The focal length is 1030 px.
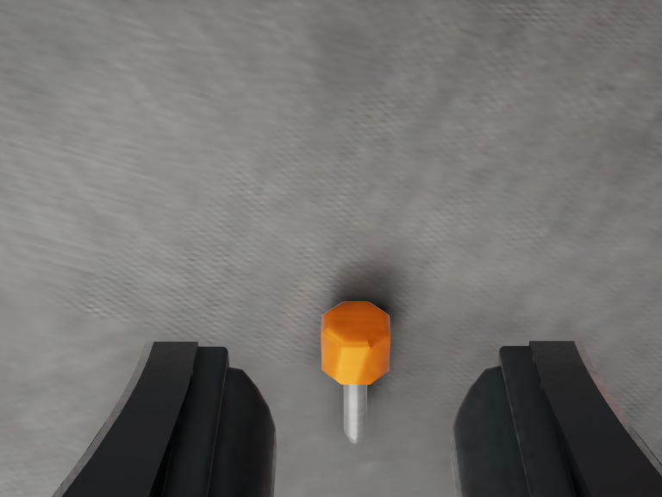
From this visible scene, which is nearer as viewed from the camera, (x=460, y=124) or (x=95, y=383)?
(x=460, y=124)

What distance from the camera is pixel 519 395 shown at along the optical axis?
0.420 feet

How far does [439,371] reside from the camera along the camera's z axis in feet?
0.590

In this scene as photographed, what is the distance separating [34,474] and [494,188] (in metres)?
0.105

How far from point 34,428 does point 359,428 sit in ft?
0.199

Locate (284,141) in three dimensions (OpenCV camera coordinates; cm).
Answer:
(-0.7, -1.6, 15.2)

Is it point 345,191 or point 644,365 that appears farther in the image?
point 644,365

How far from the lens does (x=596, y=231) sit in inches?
6.33

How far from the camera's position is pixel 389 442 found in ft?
0.627

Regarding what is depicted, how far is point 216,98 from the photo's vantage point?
0.483 ft

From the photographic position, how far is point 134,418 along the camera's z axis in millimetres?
123

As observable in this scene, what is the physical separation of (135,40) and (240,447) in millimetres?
58

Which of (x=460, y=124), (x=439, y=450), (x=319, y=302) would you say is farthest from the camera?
(x=439, y=450)

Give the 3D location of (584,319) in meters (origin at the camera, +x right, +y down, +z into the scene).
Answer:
(0.042, 0.012, 0.172)

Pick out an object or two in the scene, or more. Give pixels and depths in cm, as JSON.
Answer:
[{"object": "pin", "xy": [355, 338], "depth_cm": 16.1}]

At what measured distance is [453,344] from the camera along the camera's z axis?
176 millimetres

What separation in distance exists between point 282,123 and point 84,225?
0.037 metres

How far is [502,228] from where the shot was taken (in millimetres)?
161
